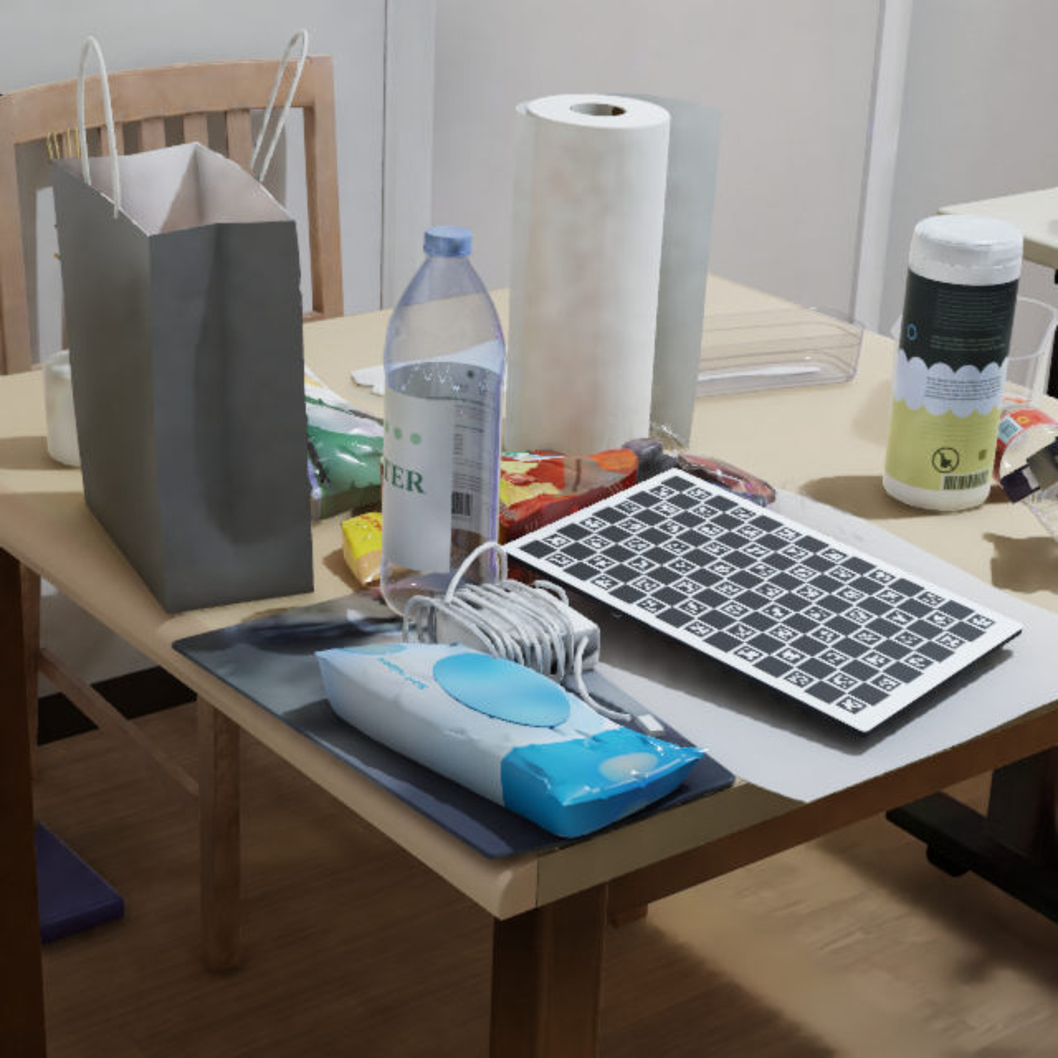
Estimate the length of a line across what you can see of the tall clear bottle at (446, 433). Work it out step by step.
Actual size ~ 7.7 cm
Edges: (383, 433), (502, 434)
Apparent size = sqrt((502 - 383)**2 + (434 - 433)**2) = 119 px
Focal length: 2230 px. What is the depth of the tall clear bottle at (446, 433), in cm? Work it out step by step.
Depth = focal length * actual size / apparent size = 2230 * 7.7 / 119 = 144.3 cm
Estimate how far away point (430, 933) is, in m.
2.531
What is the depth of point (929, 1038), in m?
2.382
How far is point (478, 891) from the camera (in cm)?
123.4
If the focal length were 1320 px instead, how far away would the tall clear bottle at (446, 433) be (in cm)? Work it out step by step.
Depth = focal length * actual size / apparent size = 1320 * 7.7 / 119 = 85.4 cm
